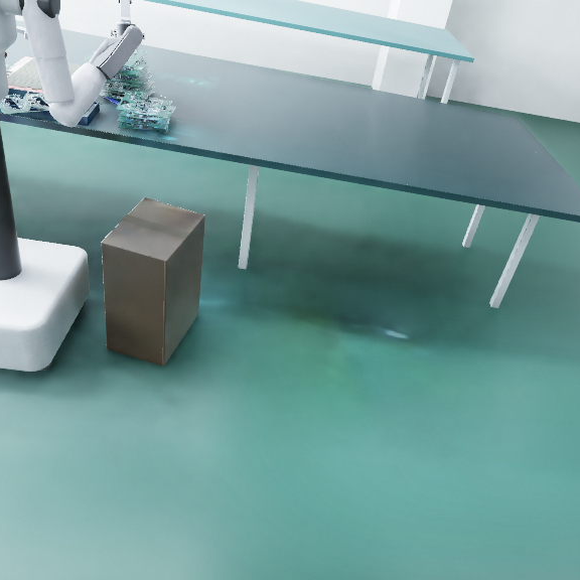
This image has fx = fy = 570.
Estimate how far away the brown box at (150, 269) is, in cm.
217.7
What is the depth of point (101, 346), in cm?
221.9
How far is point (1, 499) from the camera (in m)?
1.664
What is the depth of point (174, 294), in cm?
208.7
